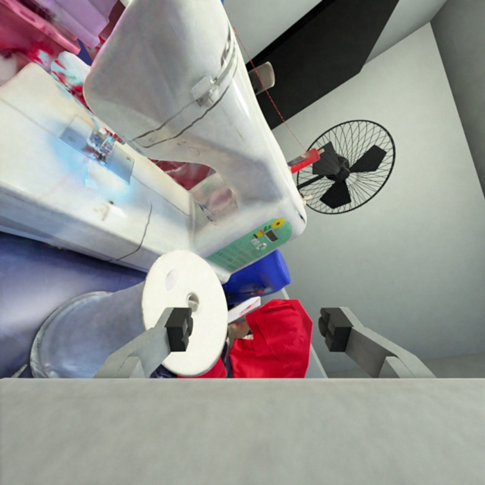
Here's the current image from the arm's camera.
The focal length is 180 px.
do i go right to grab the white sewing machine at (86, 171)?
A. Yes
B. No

B.

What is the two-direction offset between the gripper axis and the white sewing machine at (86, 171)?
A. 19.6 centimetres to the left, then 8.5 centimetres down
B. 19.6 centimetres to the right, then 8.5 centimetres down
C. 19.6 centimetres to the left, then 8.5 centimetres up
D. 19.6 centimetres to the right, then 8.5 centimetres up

C.

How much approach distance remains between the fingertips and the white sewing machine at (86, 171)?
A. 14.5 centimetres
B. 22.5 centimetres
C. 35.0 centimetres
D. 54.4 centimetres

A.

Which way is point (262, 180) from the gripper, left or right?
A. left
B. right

B.

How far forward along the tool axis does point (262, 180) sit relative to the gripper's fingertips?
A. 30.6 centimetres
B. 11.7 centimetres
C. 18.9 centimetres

C.

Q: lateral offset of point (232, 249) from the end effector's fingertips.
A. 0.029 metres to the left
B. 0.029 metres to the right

A.

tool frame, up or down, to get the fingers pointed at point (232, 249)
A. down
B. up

A.

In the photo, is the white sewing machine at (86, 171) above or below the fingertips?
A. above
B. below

A.

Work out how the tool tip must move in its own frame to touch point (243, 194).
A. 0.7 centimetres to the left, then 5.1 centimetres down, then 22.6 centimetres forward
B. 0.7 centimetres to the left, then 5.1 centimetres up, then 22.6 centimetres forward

B.

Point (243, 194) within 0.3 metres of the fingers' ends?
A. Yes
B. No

A.

